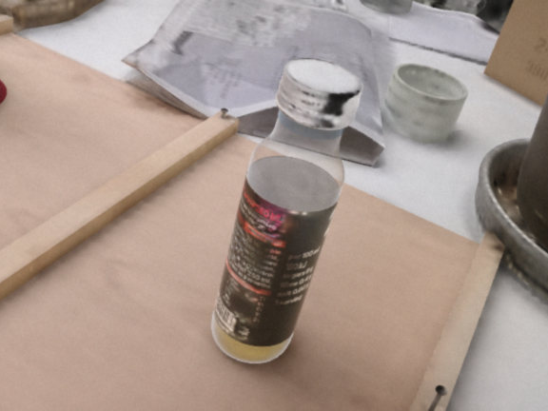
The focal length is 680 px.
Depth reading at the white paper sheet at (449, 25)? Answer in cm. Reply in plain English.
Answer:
105.9 centimeters from the camera.
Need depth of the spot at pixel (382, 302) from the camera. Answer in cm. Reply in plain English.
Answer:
The spot at pixel (382, 302) sits about 49.9 centimeters away.
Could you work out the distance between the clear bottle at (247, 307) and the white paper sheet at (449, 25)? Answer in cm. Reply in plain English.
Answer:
About 79.9 centimeters.
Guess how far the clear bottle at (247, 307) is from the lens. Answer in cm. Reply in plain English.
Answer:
It's roughly 39.7 centimeters from the lens.
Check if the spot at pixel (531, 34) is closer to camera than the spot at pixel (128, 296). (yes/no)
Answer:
no
